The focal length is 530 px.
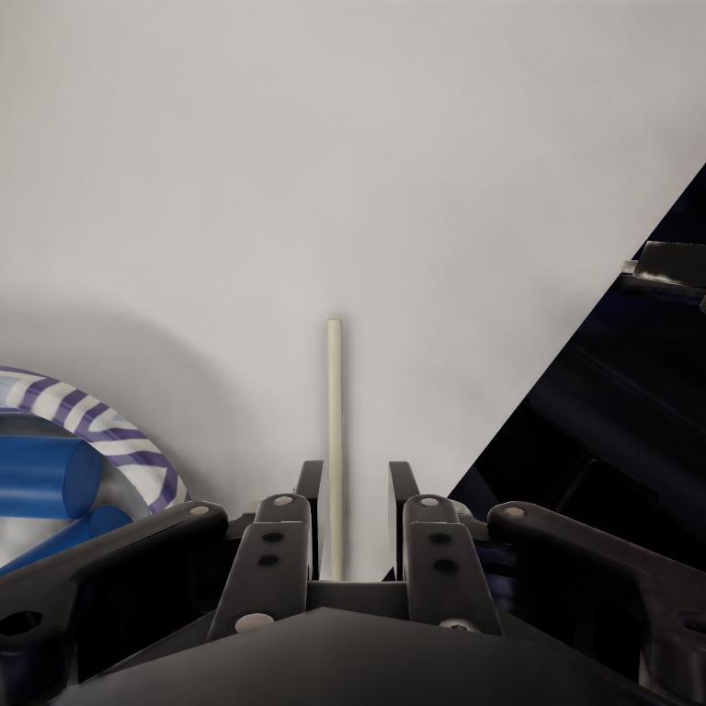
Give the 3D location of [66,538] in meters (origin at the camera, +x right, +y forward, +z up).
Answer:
(-0.104, 0.193, -0.068)

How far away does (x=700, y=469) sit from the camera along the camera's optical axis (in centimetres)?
101.9

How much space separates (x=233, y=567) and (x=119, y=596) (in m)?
0.029

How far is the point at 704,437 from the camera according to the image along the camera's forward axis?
39.70 inches

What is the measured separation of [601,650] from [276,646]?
88 millimetres

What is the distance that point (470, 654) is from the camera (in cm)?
3.3

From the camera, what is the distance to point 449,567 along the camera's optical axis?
8.2 cm

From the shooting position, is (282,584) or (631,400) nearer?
(282,584)

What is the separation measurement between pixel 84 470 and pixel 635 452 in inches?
41.17

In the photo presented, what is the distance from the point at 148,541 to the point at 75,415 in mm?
88

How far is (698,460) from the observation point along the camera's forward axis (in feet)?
3.333

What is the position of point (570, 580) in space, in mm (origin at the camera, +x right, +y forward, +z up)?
(45, 109, -47)

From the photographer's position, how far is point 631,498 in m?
0.291

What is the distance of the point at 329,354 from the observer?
20.3 centimetres

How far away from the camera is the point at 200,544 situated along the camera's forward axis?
0.111m

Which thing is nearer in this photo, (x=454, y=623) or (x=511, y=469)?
(x=454, y=623)

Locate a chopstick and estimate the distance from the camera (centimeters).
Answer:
[335,496], 21.3 centimeters

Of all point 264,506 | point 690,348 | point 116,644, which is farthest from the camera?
point 690,348
